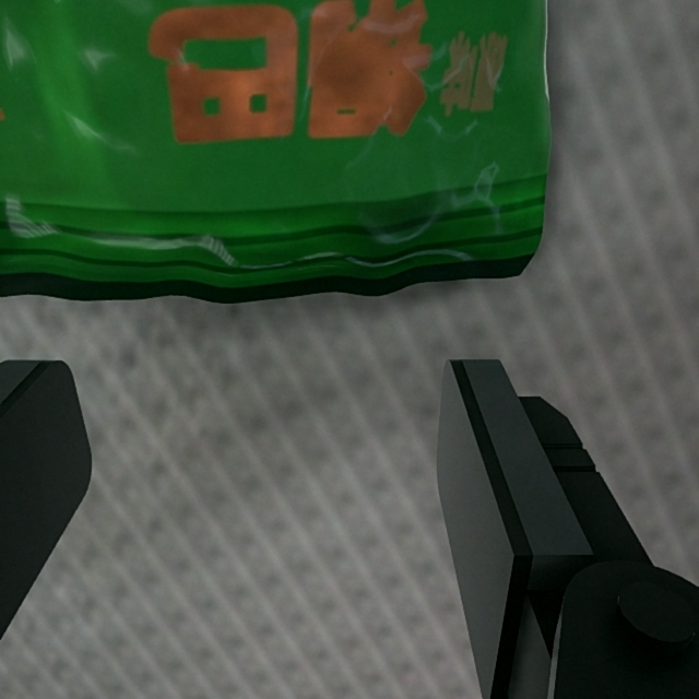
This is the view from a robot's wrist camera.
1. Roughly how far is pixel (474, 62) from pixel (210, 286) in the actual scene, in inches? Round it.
~2 in
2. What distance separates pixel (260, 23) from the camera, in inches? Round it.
~3 in
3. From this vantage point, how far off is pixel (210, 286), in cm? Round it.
~9 cm
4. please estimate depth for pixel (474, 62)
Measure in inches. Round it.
~3 in
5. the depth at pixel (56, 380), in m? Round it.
~0.08 m
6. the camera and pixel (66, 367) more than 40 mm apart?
Yes
